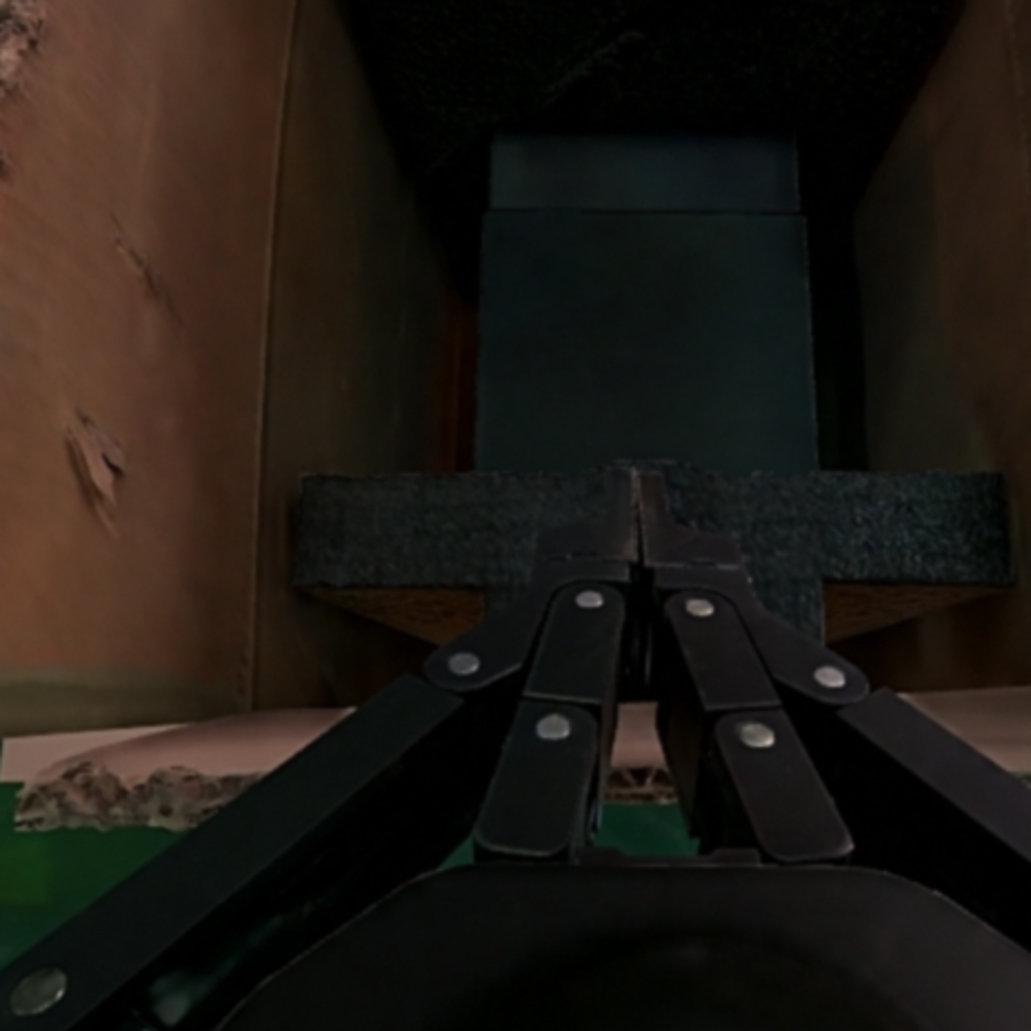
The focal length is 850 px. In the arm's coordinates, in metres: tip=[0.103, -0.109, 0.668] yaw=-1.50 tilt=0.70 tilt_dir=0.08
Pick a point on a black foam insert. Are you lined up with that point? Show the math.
Black foam insert: pixel (512, 36)
Spot straight below the gripper: (606, 665)
Offset right in the image ≈ -0.052 m
Offset up in the image ≈ 0.269 m
Image right, in the arm's axes = (cos(yaw), sin(yaw)) = (cos(-1.50), sin(-1.50)) = (0.071, -0.997)
Image up, in the arm's axes = (-sin(yaw), cos(yaw)) = (0.997, 0.071)
Move = offset right × image right + offset up × image up = -0.052 × (0.071, -0.997) + 0.269 × (0.997, 0.071) = (0.265, 0.071) m
Goal = tip + move = (0.103, -0.109) + (0.265, 0.071) = (0.368, -0.038) m
Distance to move = √(0.265² + 0.071²) = 0.274 m
Lined up (within 0.02 m)? 0.274 ≥ 0.02, so no
